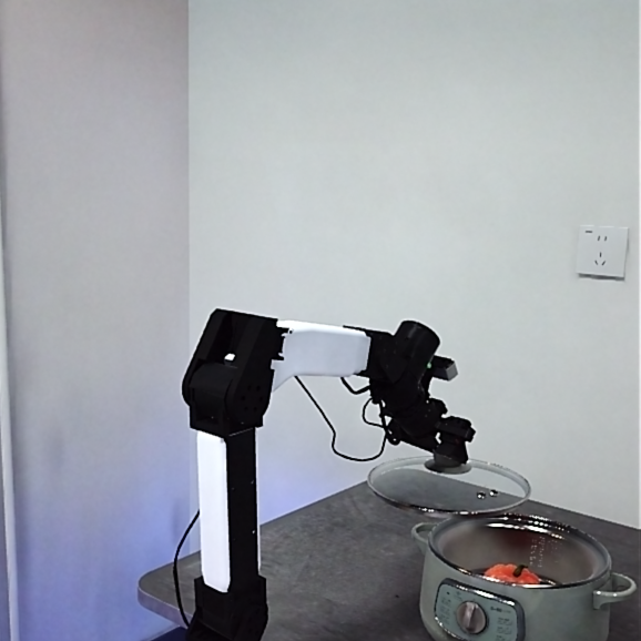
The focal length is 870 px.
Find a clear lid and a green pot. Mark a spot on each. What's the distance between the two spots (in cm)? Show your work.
Clear lid: at (447, 482), depth ≈ 123.1 cm
Green pot: at (569, 613), depth ≈ 107.1 cm
Gap across the image ≈ 18.2 cm
Depth gap = 123.1 - 107.1 = 16.0 cm
Straight-line distance = √(gap across the image² + depth gap²) = √(18.2² + 16.0²) = 24.2 cm
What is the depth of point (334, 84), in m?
1.89
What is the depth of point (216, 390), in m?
0.93
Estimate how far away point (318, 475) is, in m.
2.08
